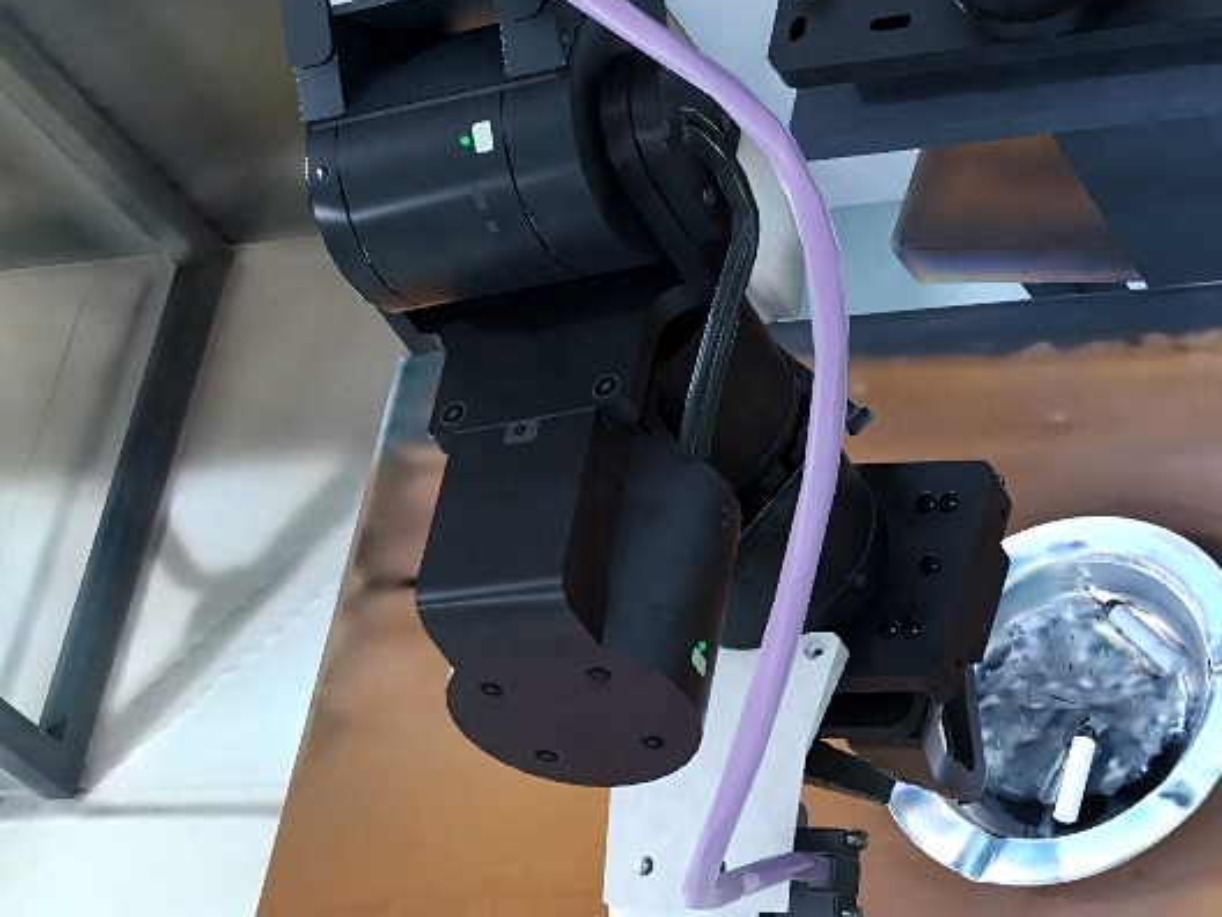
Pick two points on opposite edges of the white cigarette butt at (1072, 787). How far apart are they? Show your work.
Real size ≈ 3.0 cm
Endpoints: (1063, 821), (1089, 725)
Size in pixels = sqrt((1089 - 1063)^2 + (821 - 725)^2) = 99 px
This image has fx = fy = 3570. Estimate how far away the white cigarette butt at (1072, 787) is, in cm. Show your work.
Distance from the camera = focal length * real size / size in pixels = 3570 * 3.0 / 99 = 108.2 cm
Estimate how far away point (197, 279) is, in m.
2.170
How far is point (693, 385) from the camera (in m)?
0.768
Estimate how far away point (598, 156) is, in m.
0.752
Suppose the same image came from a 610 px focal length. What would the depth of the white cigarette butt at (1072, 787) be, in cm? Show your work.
Distance from the camera = focal length * real size / size in pixels = 610 * 3.0 / 99 = 18.5 cm
